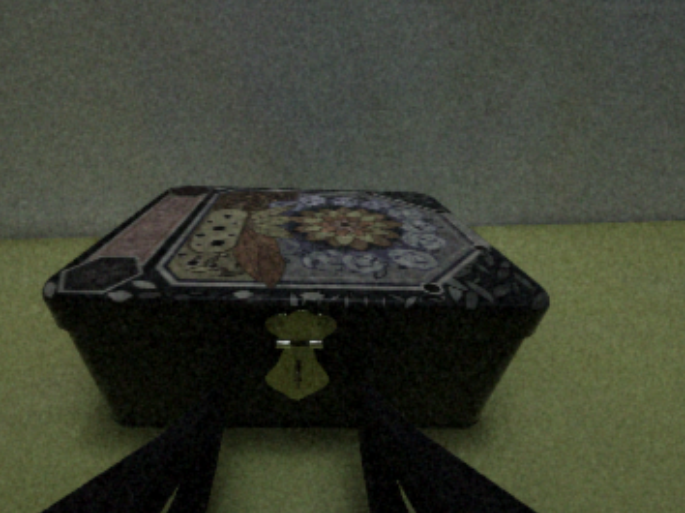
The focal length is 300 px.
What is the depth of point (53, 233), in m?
0.28
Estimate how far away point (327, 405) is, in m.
0.12
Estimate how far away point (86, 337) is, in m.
0.10
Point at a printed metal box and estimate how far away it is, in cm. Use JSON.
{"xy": [415, 283], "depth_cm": 10.3}
